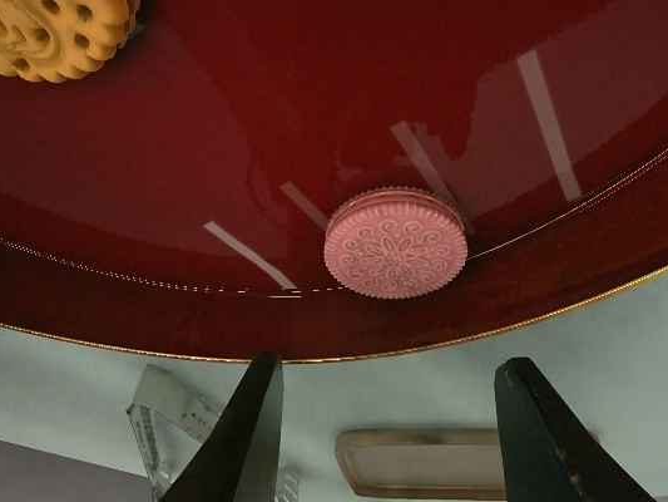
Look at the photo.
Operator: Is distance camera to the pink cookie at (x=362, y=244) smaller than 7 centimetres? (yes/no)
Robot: no
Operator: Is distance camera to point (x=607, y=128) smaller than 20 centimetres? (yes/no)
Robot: yes
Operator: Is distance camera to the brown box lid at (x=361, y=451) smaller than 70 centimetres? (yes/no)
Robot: yes
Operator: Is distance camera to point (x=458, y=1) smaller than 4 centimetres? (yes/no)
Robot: no
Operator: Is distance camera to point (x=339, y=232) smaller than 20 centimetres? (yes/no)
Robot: yes
